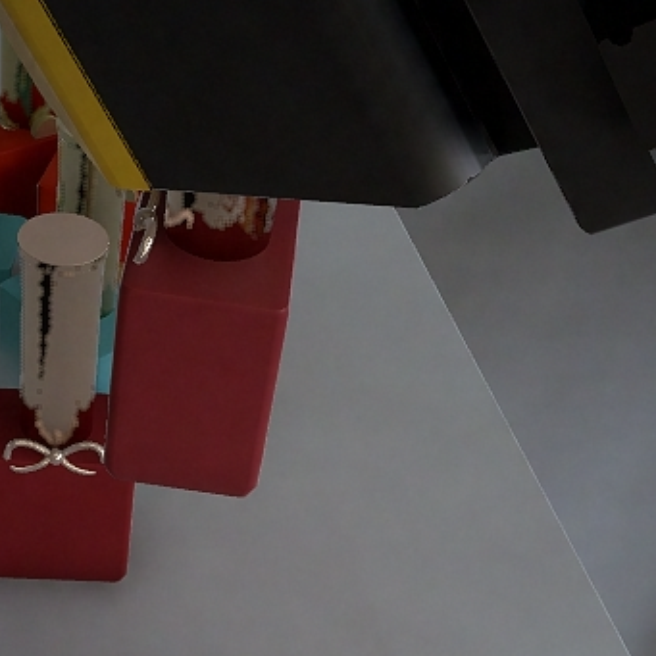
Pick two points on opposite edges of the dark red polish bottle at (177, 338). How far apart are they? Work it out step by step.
Physical size ≈ 2.1 cm
Edge pixels: (115, 332), (282, 350)
Apparent size = √((282 - 115)² + (350 - 332)²) = 168 px
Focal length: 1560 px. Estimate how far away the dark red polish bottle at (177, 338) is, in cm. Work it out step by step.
Depth = focal length · physical size / apparent size = 1560 · 2.1 / 168 = 19.5 cm
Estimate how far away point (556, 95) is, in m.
0.121
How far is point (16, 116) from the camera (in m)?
0.349
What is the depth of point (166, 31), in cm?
14.8
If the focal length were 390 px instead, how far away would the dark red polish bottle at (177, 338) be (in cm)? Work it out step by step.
Depth = focal length · physical size / apparent size = 390 · 2.1 / 168 = 4.9 cm
